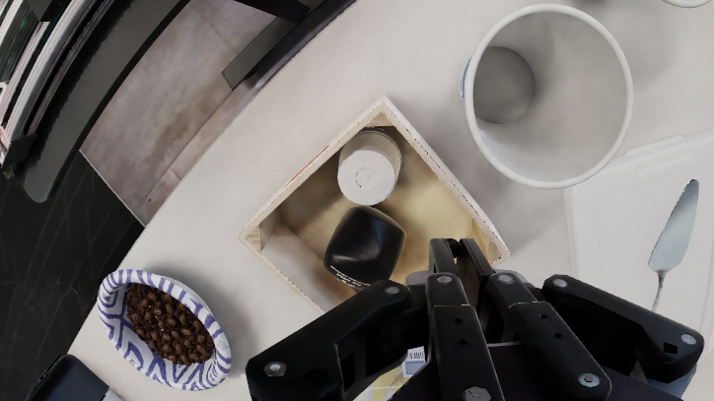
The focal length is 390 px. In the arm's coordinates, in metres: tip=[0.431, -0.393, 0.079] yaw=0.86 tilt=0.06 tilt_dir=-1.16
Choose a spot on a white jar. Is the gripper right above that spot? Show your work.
White jar: pixel (377, 173)
Going straight down, the gripper lands at: (424, 177)
Offset right in the picture ≈ -0.034 m
Offset up in the picture ≈ 0.015 m
Picture right, in the arm's axes = (cos(yaw), sin(yaw)) = (cos(0.86), sin(0.86)) = (0.652, 0.758)
Picture up, in the arm's axes = (-sin(yaw), cos(yaw)) = (-0.758, 0.652)
Move = offset right × picture right + offset up × picture up = -0.034 × (0.652, 0.758) + 0.015 × (-0.758, 0.652) = (-0.034, -0.016) m
New position = tip + move = (0.431, -0.393) + (-0.034, -0.016) = (0.397, -0.409) m
Distance to move = √((-0.034)² + (-0.016)²) = 0.038 m
Lined up (within 0.02 m)? 0.038 ≥ 0.02, so no
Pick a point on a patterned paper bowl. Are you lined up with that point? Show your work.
Patterned paper bowl: pixel (110, 287)
Going straight down, the gripper lands at: (424, 177)
Offset right in the picture ≈ -0.286 m
Offset up in the picture ≈ -0.093 m
Picture right, in the arm's axes = (cos(yaw), sin(yaw)) = (cos(0.86), sin(0.86)) = (0.652, 0.758)
Picture up, in the arm's axes = (-sin(yaw), cos(yaw)) = (-0.758, 0.652)
Move = offset right × picture right + offset up × picture up = -0.286 × (0.652, 0.758) + (-0.093) × (-0.758, 0.652) = (-0.116, -0.277) m
New position = tip + move = (0.431, -0.393) + (-0.116, -0.277) = (0.315, -0.670) m
Distance to move = √((-0.116)² + (-0.277)²) = 0.300 m
Lined up (within 0.02 m)? 0.300 ≥ 0.02, so no
